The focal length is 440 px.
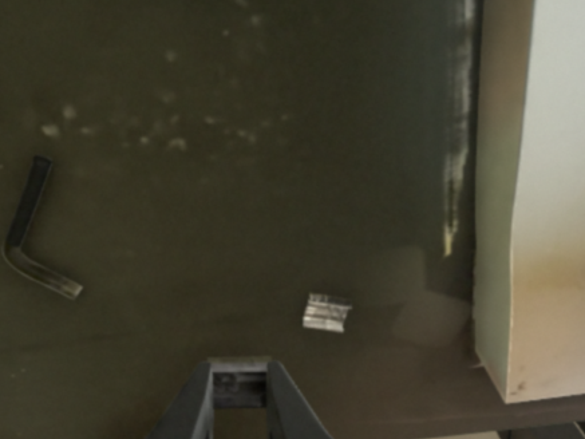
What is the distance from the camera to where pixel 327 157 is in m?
0.137

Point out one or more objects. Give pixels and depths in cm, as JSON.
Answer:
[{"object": "hex key", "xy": [26, 214], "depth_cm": 13.5}]

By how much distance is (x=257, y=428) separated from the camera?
0.627 ft

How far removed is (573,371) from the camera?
0.148 meters

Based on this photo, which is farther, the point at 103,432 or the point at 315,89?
the point at 103,432

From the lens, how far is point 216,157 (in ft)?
0.443

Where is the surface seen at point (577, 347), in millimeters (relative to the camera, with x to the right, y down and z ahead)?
(87, 40, 143)

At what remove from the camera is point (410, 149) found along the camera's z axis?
0.138 m

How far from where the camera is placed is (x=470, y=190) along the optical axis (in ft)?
0.476

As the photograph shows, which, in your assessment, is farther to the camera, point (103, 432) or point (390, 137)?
point (103, 432)

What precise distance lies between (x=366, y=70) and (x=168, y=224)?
3.05 inches

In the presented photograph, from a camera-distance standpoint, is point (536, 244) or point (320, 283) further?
point (320, 283)

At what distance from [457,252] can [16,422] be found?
0.644ft

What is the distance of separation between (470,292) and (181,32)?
0.129m

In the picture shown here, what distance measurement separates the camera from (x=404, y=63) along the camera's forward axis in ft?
0.415

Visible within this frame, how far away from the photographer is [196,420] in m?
0.075

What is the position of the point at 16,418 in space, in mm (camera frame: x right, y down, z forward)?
(-122, 87, 182)
